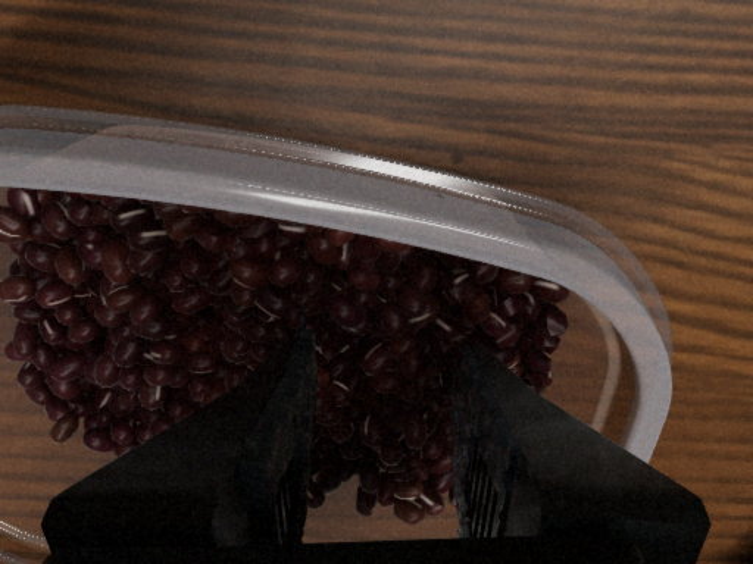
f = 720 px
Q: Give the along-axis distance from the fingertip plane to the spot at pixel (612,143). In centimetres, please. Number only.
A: 5.2
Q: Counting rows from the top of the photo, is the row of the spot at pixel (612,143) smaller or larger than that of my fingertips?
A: smaller
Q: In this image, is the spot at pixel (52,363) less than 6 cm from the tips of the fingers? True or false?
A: false
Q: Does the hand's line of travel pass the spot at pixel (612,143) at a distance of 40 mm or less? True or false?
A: false
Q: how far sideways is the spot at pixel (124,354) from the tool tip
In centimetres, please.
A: 6.2 to the left
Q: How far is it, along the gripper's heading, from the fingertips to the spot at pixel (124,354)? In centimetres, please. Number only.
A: 0.7
